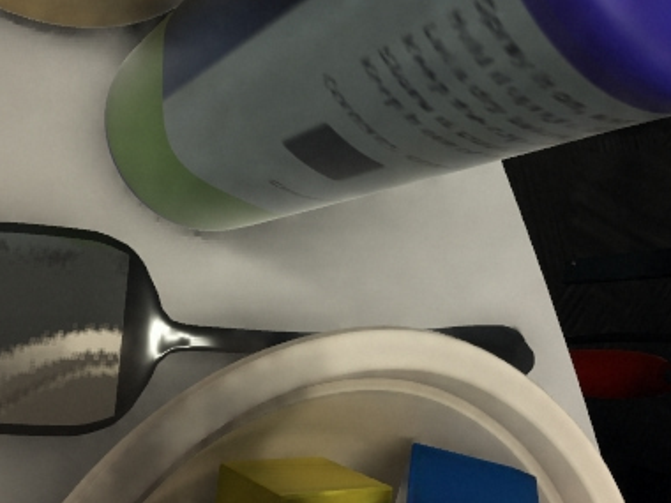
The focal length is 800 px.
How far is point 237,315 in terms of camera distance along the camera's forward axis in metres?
0.20

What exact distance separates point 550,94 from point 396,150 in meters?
0.03

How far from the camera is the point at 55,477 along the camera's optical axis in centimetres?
17.5

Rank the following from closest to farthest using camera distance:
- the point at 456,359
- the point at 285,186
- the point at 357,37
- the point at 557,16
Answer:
the point at 557,16 → the point at 357,37 → the point at 285,186 → the point at 456,359

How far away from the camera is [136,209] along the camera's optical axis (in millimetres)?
190

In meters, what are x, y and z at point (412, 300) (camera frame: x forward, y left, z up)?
(0.232, -0.022, -0.014)

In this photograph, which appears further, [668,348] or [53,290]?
[668,348]

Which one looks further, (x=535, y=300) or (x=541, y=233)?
(x=541, y=233)

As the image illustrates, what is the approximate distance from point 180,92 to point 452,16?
0.229 ft

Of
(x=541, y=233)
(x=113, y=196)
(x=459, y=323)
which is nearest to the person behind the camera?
(x=113, y=196)

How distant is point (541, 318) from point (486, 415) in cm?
9.0

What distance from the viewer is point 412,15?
91 millimetres

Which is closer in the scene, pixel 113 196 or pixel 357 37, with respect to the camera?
pixel 357 37

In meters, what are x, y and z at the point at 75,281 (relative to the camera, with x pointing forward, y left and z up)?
(0.178, 0.058, -0.007)

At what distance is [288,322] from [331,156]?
0.09 metres

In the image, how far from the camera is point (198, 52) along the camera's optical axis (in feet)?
0.44

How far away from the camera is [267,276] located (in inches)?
8.15

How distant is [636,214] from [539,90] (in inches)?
57.54

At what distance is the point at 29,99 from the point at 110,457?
0.09 meters

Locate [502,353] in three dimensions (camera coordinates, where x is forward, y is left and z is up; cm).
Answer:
(24.1, -5.0, -3.1)

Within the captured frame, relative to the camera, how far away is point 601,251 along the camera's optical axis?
4.558 feet

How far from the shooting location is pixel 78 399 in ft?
0.58

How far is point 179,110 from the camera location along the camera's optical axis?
0.479 feet
